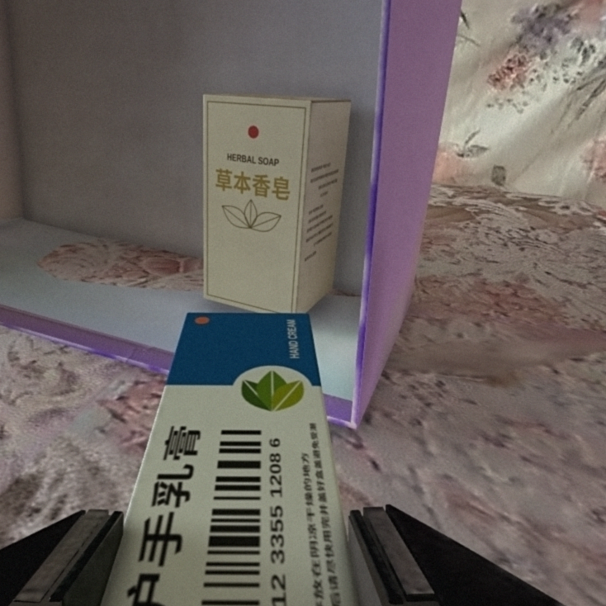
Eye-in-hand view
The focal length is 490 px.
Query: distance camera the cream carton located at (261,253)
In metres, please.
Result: Depth: 0.224 metres.
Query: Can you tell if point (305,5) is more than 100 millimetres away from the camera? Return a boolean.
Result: True
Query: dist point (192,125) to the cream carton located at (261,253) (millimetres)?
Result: Around 113 millimetres.
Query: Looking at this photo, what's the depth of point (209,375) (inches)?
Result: Looks like 4.0 inches.
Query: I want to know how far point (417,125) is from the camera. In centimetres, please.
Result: It's 18.3 centimetres away.
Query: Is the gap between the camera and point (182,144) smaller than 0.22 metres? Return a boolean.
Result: False
